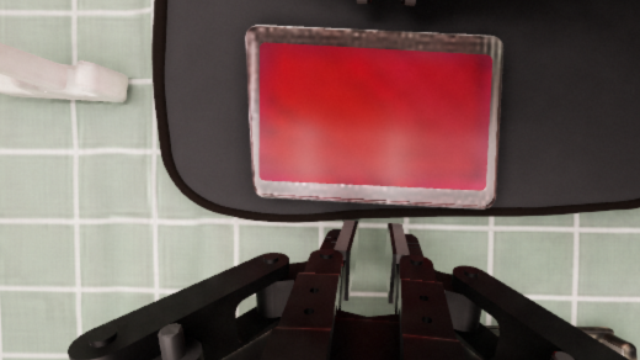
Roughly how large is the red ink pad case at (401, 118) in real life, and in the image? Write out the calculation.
Physical size ≈ 12.7 cm
Endpoints: (248, 111), (499, 123)
Size in pixels = √((499 − 248)² + (123 − 111)²) = 251 px
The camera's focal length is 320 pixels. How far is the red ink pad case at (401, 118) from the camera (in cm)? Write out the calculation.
Depth = focal length × physical size / size in pixels = 320 × 12.7 / 251 = 16.2 cm
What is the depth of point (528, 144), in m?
0.169
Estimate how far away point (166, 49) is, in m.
0.171
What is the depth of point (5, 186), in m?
0.178
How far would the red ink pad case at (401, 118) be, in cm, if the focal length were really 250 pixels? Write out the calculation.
Depth = focal length × physical size / size in pixels = 250 × 12.7 / 251 = 12.6 cm
